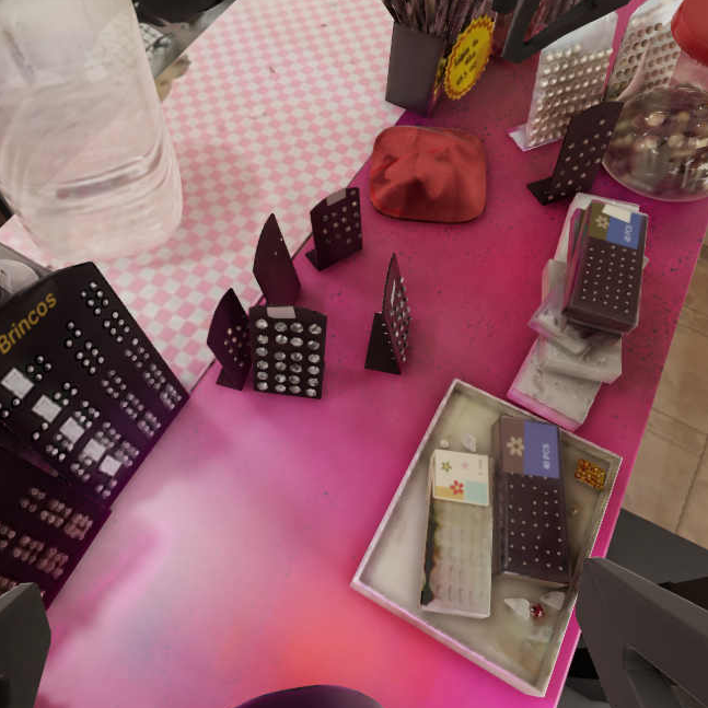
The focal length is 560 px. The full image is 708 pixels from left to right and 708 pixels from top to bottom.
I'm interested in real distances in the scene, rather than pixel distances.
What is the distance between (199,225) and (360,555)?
14.37 inches

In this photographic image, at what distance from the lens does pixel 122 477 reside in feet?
1.44

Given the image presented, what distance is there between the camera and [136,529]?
433 millimetres

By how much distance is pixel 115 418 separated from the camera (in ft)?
1.36

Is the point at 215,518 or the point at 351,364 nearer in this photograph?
the point at 215,518

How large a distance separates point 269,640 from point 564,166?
0.51 meters

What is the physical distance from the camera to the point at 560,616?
1.336ft

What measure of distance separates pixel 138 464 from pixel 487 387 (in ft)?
1.01

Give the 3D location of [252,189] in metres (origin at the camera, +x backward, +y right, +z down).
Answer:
(-0.609, -0.113, -0.180)

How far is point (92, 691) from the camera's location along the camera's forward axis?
14.96 inches

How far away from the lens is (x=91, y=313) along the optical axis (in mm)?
365

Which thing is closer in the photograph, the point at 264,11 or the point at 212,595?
the point at 212,595

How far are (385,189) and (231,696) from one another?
476 millimetres

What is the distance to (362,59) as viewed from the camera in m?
0.72

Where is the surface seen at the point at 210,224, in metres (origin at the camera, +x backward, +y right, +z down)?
(-0.583, -0.153, -0.136)

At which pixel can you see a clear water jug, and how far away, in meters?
(94, 178), 0.454 meters

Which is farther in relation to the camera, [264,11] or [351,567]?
[264,11]

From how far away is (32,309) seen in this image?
323 millimetres
